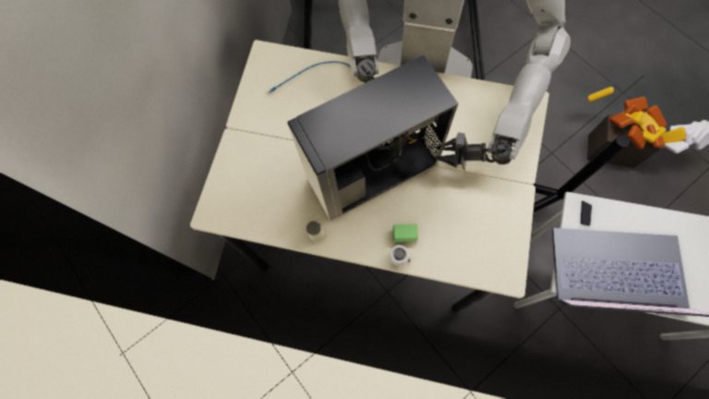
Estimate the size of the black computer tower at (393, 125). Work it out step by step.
True size ≈ 47.3 cm
Opposite edges: (305, 172), (453, 95)
Apparent size = √((453 − 305)² + (172 − 95)²) = 167 px
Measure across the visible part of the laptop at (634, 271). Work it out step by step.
True size ≈ 45.8 cm
Opposite edges: (554, 266), (684, 275)
Apparent size = √((684 − 554)² + (275 − 266)²) = 130 px
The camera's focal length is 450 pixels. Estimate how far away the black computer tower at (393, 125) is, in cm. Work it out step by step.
Depth = focal length × true size / apparent size = 450 × 47.3 / 167 = 127.5 cm
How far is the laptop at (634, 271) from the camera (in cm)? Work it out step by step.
Depth = focal length × true size / apparent size = 450 × 45.8 / 130 = 158.5 cm
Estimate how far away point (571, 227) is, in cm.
171.3
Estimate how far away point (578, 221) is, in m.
1.72
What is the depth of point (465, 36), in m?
2.77
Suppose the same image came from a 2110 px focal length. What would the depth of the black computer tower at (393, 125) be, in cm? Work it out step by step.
Depth = focal length × true size / apparent size = 2110 × 47.3 / 167 = 597.6 cm
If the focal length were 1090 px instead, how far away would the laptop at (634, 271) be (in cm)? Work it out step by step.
Depth = focal length × true size / apparent size = 1090 × 45.8 / 130 = 384.0 cm
